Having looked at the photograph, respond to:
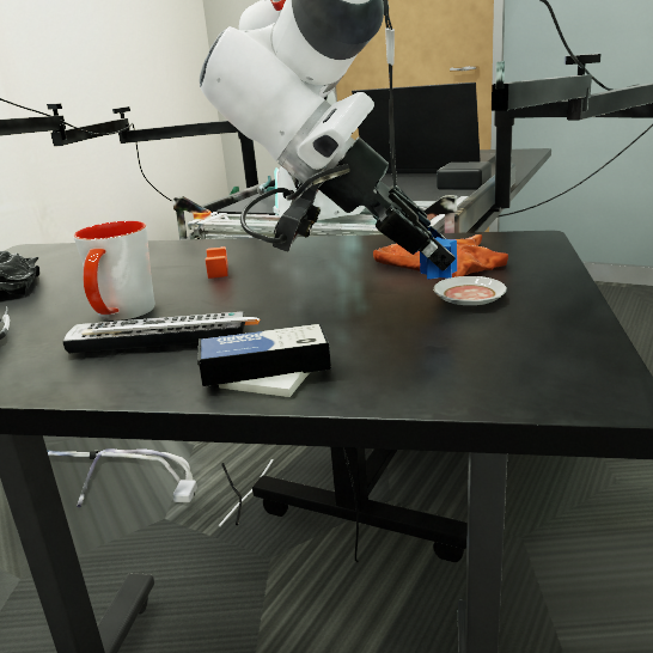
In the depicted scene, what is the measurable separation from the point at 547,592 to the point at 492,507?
2.254 ft

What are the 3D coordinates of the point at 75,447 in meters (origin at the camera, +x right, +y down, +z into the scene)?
(-0.842, 0.408, 2.152)

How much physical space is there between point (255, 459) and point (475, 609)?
112.4 centimetres

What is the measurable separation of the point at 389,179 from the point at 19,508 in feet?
4.037

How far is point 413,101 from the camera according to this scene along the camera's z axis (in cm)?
171.2

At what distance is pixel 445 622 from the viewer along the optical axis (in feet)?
4.524

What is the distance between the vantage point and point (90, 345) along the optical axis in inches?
28.46

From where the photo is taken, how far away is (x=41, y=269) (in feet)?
3.496

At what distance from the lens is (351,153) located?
2.324 ft

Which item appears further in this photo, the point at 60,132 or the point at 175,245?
the point at 60,132

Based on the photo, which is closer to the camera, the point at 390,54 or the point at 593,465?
the point at 390,54

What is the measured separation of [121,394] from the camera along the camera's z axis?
0.638 m

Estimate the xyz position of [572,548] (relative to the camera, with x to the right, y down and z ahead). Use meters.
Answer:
(0.591, 0.533, 1.555)

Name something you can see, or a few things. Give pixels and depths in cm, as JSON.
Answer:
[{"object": "whiteboard eraser box", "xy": [284, 345], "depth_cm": 62.7}, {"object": "blue block", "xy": [433, 269], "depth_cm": 76.1}, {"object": "white square slab", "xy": [287, 386], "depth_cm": 60.6}]

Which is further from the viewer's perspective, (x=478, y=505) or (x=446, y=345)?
(x=478, y=505)

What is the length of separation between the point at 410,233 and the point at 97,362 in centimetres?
37.4

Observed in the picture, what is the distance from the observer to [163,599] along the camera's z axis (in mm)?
1495

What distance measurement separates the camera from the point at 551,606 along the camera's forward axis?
1.397 m
